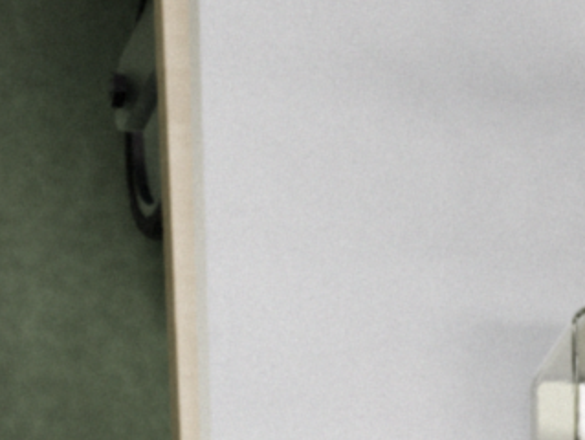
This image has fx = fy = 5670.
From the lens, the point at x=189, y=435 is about 2.49 m away.
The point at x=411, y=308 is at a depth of 2.52 m.
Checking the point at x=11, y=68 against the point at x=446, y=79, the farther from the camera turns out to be the point at x=11, y=68.
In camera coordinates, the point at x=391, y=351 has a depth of 2.51 m.
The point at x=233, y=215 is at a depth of 2.51 m.
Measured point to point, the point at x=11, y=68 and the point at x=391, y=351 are 0.76 m apart.
